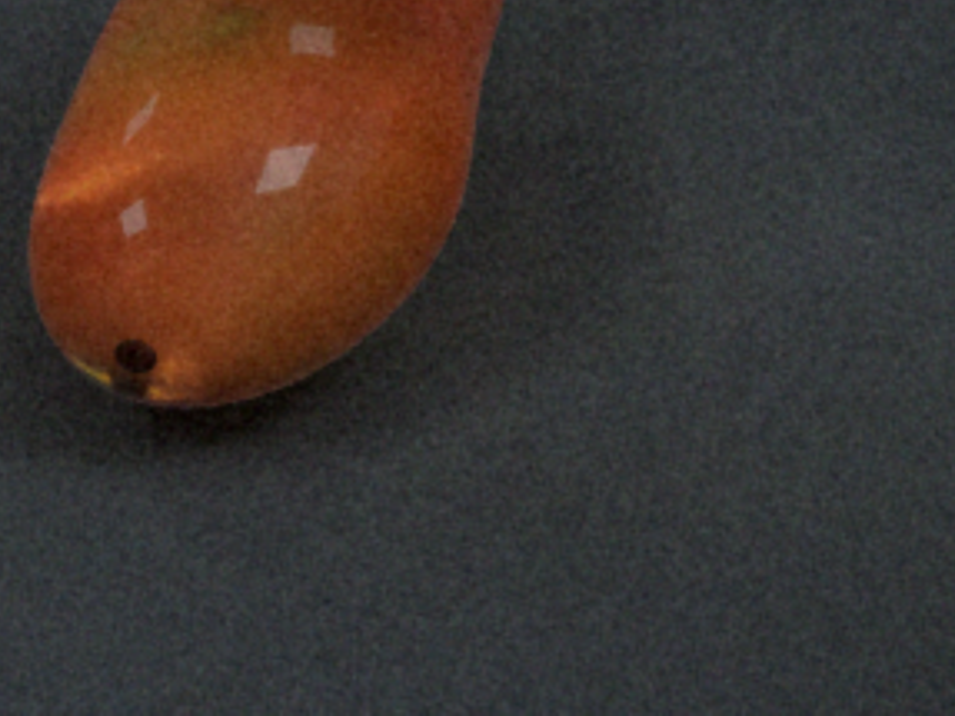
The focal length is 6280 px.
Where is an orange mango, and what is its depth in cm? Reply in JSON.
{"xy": [201, 271], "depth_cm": 99.9}
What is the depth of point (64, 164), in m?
1.015
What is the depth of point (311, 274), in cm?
100.4
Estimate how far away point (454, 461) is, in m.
1.025
